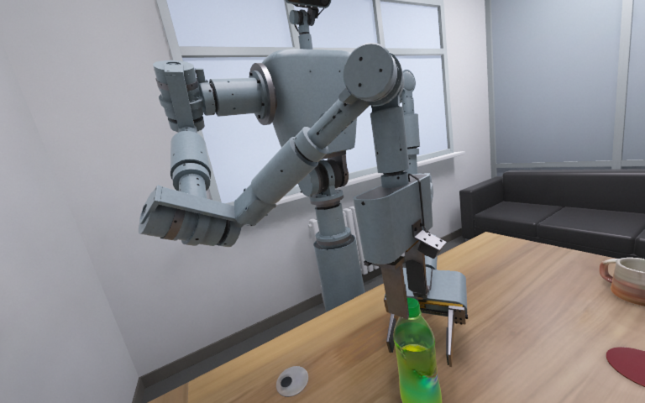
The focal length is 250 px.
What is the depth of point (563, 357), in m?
0.463
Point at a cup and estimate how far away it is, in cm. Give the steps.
Pixel: (622, 281)
Opposite edges: (622, 258), (622, 298)
Size in the image = 298 − 258 = 40 px
Real size ≈ 9.1 cm
Depth = focal length × real size ÷ size in the image = 250 × 9.1 ÷ 40 = 56.9 cm
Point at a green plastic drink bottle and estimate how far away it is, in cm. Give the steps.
Pixel: (409, 339)
Opposite edges: (397, 360), (435, 356)
Size in the image = √((435 − 397)² + (360 − 356)²) = 38 px
Real size ≈ 6.1 cm
Depth = focal length × real size ÷ size in the image = 250 × 6.1 ÷ 38 = 40.1 cm
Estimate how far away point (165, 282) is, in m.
1.482
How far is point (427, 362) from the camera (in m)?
0.375
